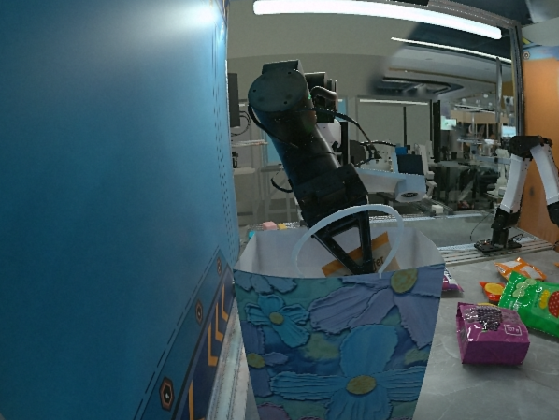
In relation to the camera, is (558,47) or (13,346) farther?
(558,47)

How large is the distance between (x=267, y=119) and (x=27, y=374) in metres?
0.282

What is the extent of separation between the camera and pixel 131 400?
226mm

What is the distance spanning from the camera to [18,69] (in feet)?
0.413

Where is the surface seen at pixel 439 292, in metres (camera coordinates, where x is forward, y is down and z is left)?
(0.256, 0.081, -0.158)

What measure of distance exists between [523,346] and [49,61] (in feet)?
2.348

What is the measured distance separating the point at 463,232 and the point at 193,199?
107.4cm

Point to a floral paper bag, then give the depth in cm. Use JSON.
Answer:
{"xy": [330, 353], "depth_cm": 27.4}

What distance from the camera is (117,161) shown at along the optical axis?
27.0 centimetres

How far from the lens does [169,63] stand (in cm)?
40.4

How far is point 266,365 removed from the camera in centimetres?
29.8

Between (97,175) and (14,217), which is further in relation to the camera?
(97,175)

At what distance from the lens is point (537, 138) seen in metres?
0.618

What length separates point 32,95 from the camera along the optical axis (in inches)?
5.68

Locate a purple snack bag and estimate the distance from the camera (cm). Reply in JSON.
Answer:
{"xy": [477, 338], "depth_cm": 39.5}

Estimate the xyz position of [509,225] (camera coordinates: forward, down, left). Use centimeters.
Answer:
(79.0, 4.3, -77.7)

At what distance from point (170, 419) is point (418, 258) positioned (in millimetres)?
382

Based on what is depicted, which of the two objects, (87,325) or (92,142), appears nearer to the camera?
(87,325)

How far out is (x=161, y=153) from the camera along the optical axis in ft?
1.272
